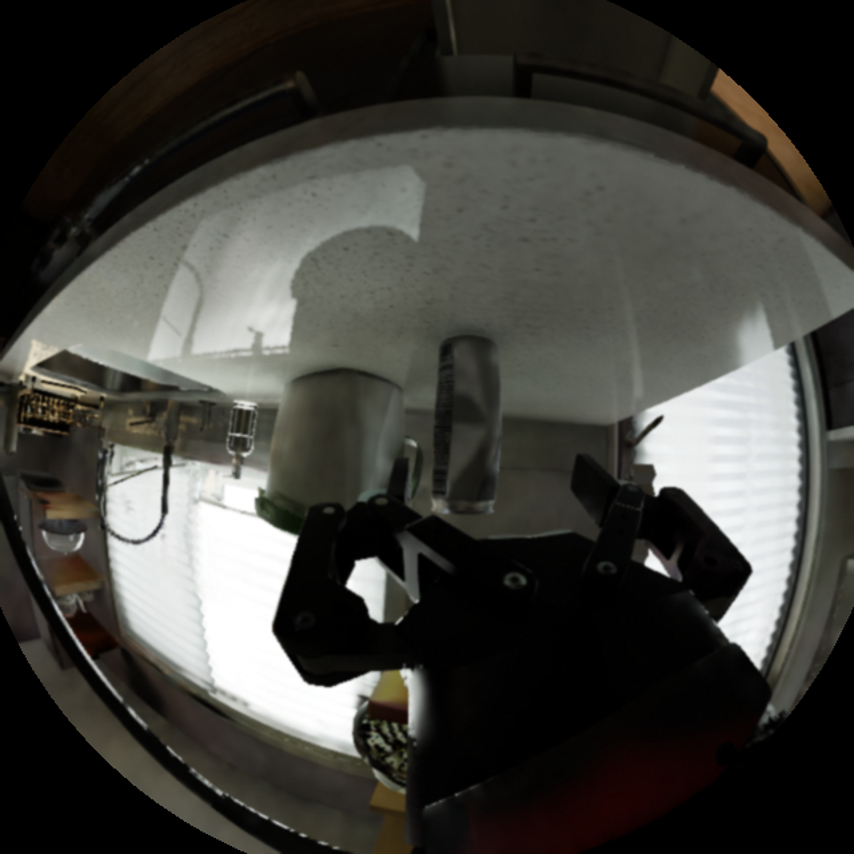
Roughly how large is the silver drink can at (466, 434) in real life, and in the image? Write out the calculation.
Actual size ≈ 15.3 cm
Edges: (462, 514), (472, 333)
Size in the image = √((472 - 462)² + (514 - 333)²) = 181 px
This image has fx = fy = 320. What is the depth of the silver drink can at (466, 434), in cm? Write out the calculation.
Depth = focal length × actual size / size in the image = 320 × 15.3 / 181 = 27.0 cm
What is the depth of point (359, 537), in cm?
10.5
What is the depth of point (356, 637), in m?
0.063
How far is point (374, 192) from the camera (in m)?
0.120
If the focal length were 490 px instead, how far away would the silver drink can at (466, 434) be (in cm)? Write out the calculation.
Depth = focal length × actual size / size in the image = 490 × 15.3 / 181 = 41.4 cm
